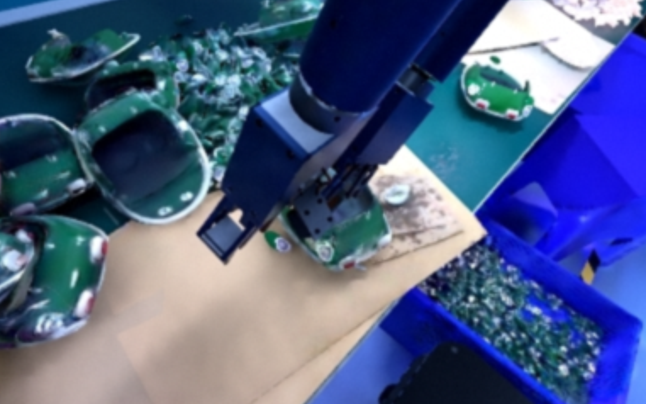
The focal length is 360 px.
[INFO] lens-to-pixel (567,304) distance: 115 cm.
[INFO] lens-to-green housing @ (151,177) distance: 47 cm.
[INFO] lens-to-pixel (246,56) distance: 62 cm.
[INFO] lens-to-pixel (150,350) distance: 37 cm.
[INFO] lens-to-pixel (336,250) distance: 45 cm.
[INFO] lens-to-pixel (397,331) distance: 115 cm.
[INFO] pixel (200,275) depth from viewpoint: 44 cm.
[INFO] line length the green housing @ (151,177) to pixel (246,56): 28 cm.
